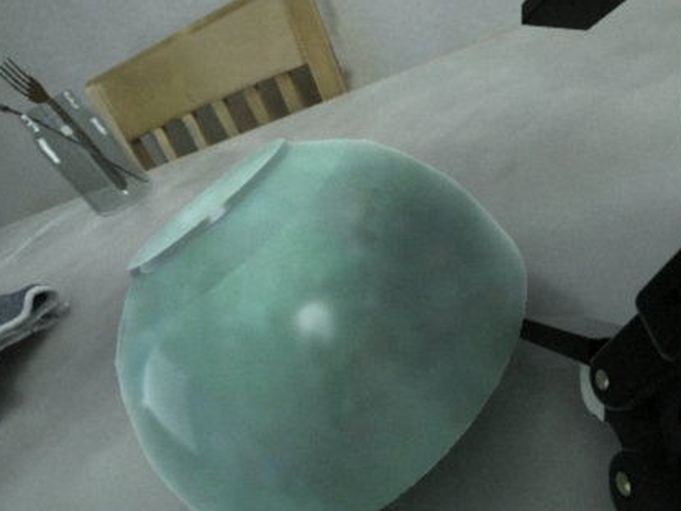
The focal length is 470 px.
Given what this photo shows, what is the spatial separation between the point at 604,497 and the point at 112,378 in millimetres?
263

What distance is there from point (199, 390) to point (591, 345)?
91mm

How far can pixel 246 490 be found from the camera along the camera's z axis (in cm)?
11.6

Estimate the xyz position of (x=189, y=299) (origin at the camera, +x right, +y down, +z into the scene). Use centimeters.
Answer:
(-3.7, 1.1, 12.0)

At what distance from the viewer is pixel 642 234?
0.172 m

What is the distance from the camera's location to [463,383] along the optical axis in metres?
0.113

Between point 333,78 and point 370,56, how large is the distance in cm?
12.1

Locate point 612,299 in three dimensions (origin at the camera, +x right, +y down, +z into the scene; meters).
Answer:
(0.096, 0.016, 0.156)

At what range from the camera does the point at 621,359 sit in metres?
0.085

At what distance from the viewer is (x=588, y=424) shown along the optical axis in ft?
0.421

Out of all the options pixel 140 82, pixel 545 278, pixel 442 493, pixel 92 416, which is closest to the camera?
pixel 442 493

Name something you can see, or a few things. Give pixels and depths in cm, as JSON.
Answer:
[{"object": "utensil", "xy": [35, 87], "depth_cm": 52.6}, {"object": "mint green bowl", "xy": [363, 303], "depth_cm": 11.0}, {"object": "chair", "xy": [179, 78], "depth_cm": 71.5}, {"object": "clear glass jar", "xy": [74, 122], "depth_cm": 55.4}]

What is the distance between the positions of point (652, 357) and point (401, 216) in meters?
0.065

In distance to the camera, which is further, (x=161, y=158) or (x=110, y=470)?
(x=161, y=158)

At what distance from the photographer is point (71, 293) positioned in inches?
17.56

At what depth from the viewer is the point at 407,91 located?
1.500 ft

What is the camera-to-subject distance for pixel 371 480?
0.364 feet

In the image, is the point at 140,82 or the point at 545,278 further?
the point at 140,82
